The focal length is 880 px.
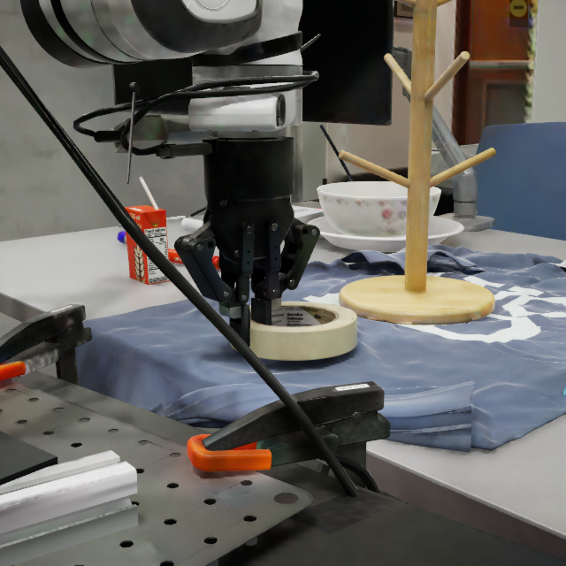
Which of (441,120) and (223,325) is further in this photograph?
(441,120)

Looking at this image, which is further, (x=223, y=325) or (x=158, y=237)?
(x=158, y=237)

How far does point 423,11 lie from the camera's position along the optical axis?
2.831 feet

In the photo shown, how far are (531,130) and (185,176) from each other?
835 mm

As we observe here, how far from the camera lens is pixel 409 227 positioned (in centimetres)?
91.6

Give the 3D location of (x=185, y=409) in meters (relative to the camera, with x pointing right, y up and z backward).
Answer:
(-0.078, -0.100, -0.701)

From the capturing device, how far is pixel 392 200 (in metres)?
1.187

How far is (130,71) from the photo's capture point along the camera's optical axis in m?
1.714

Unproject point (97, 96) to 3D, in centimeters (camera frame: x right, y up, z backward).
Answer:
(-41.7, 41.9, -198.6)

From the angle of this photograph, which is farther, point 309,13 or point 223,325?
point 309,13

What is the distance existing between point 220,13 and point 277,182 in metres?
0.144

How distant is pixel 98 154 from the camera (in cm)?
201.3

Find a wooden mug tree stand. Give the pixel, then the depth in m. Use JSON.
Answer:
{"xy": [424, 308], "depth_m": 0.876}

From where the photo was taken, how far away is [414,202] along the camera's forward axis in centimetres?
90.8

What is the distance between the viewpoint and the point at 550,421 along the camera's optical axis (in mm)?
633

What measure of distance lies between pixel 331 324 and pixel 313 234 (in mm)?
78

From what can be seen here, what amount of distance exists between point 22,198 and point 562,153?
1.140m

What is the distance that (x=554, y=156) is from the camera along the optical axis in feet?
5.918
